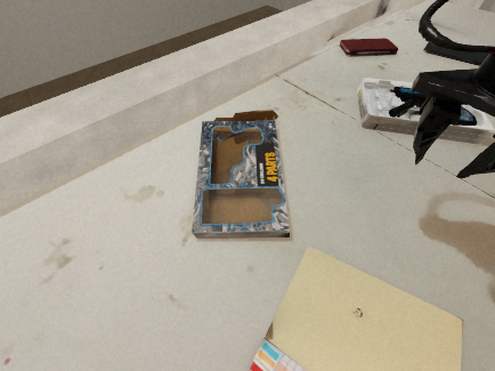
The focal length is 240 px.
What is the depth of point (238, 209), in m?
0.427
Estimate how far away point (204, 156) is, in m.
0.475
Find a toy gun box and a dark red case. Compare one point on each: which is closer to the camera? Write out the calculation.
Toy gun box: at (234, 196), depth ≈ 44.4 cm
Dark red case: at (388, 49), depth ≈ 73.4 cm
Depths: 44.4 < 73.4
Closer to the camera: toy gun box
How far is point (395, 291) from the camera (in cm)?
33.4
